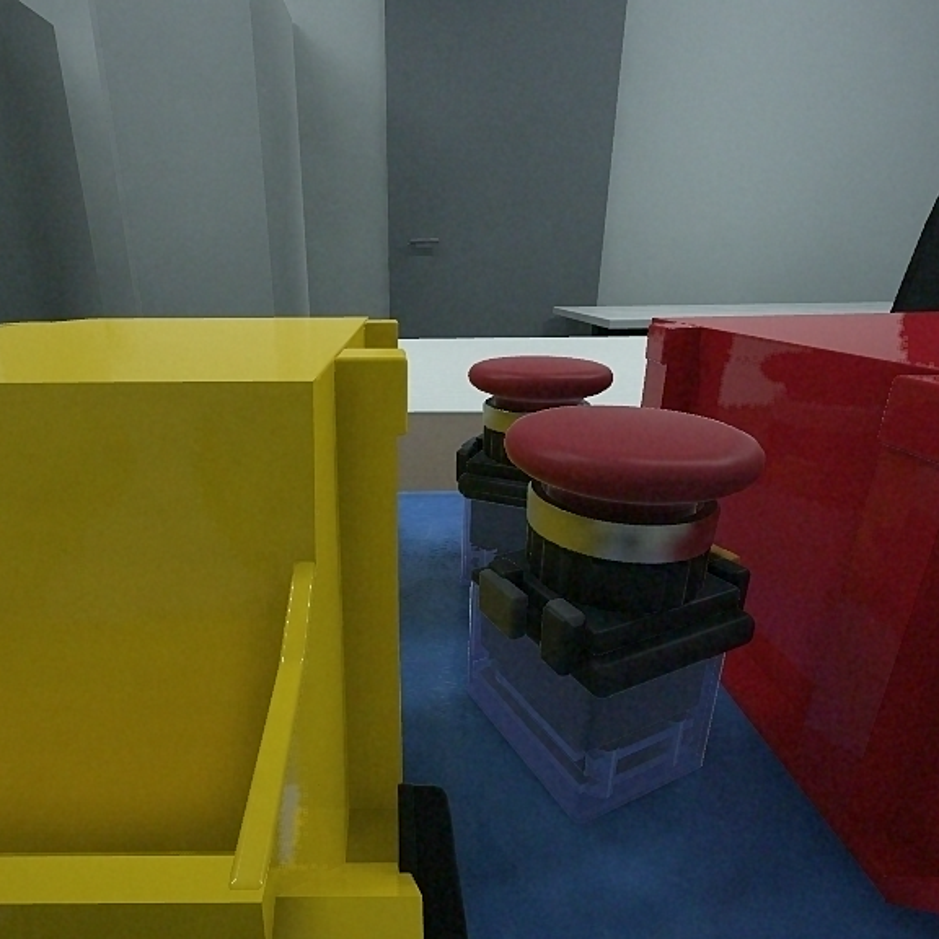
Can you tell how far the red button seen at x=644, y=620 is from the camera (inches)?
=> 3.5
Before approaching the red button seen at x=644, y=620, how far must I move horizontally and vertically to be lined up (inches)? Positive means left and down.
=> [-1.7, -1.0]
